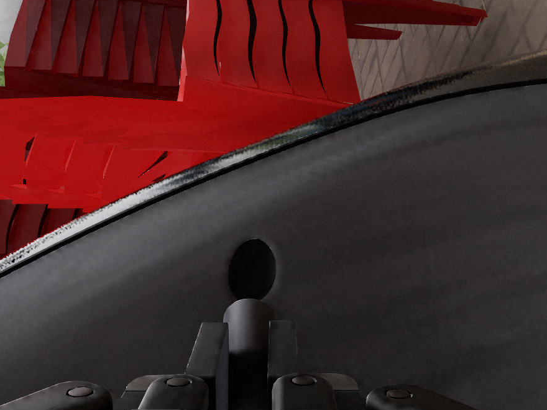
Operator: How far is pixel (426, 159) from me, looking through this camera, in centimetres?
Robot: approx. 26.9 cm
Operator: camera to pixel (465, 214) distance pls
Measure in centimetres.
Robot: approx. 26.0 cm
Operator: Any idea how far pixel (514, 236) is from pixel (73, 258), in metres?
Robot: approx. 0.155 m
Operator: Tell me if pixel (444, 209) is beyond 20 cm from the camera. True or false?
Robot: true
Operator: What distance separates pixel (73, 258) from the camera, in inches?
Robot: approx. 10.6 in
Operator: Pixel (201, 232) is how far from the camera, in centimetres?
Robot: approx. 26.3 cm
